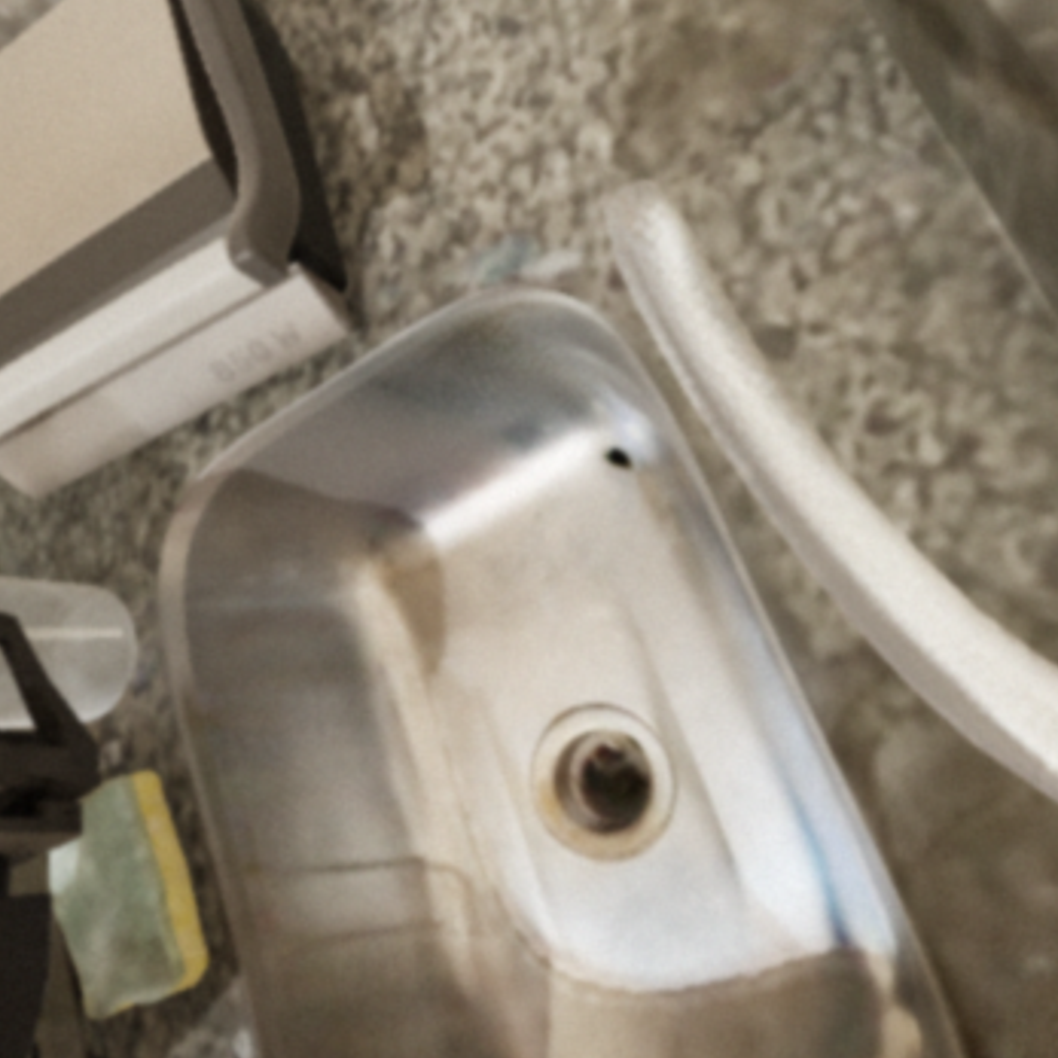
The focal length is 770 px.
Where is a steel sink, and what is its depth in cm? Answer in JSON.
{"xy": [583, 894], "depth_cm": 47.8}
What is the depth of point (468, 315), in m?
0.38
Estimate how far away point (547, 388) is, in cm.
45.2
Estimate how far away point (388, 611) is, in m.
0.54
